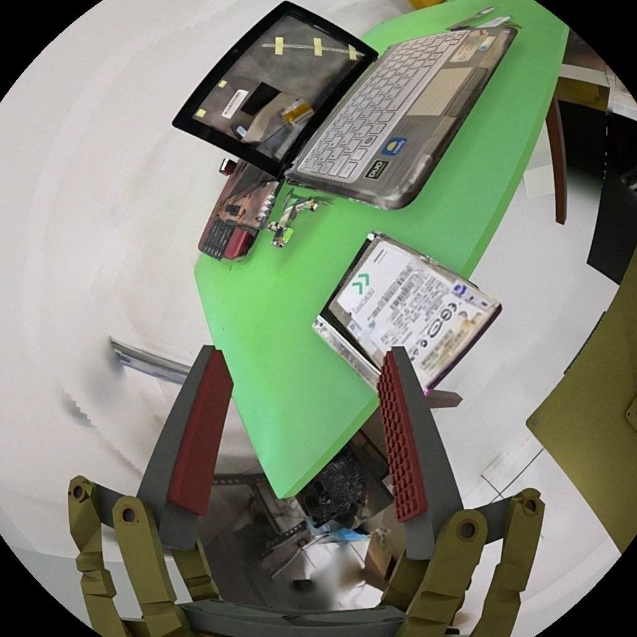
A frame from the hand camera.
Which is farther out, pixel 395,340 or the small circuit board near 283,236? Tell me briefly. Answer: That would be the small circuit board near 283,236.
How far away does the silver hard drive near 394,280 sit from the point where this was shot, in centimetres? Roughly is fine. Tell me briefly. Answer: Its depth is about 15 centimeters.
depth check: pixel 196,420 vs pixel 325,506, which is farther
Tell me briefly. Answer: My answer is pixel 325,506.
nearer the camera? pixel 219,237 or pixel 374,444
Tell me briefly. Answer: It looks like pixel 219,237 is nearer.
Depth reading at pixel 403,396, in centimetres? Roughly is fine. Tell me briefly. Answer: Estimated at 8 centimeters.
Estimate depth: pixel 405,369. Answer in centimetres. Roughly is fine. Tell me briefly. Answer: It's 8 centimeters away.
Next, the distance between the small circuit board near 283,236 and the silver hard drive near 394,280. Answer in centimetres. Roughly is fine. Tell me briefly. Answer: Estimated: 16 centimeters.
